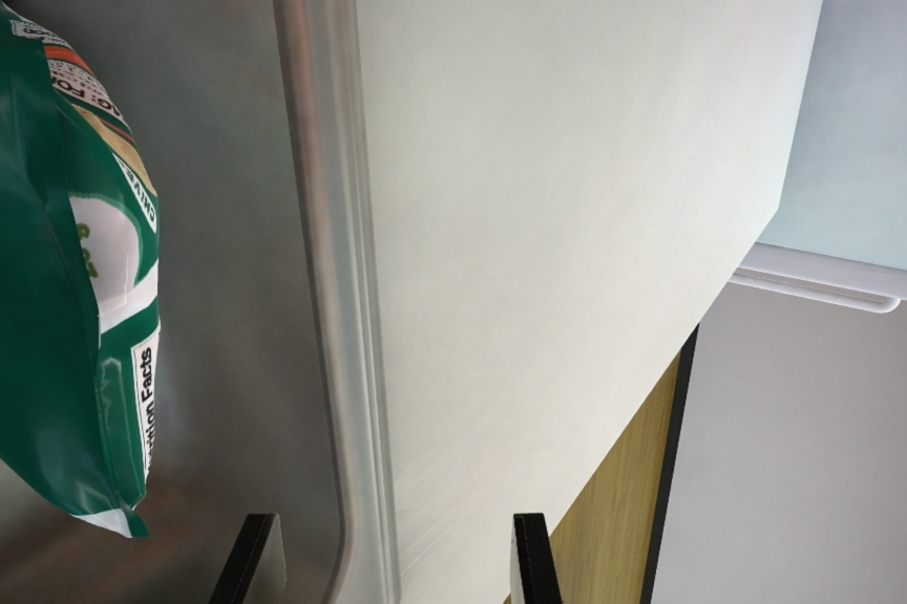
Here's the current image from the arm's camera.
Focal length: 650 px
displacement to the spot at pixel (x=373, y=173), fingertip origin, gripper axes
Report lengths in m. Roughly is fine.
0.02 m left / 0.07 m up / 0.11 m forward.

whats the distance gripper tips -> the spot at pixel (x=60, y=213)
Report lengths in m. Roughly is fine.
0.10 m.

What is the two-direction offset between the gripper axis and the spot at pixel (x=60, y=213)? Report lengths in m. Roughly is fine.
0.07 m left / 0.08 m up.

